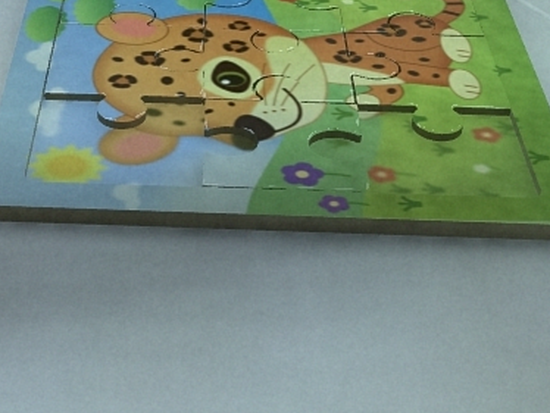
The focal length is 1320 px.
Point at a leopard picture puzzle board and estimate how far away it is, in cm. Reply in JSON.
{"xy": [430, 191], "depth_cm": 31.8}
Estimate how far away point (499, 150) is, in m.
0.333
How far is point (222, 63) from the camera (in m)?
0.365
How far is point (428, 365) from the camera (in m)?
0.270
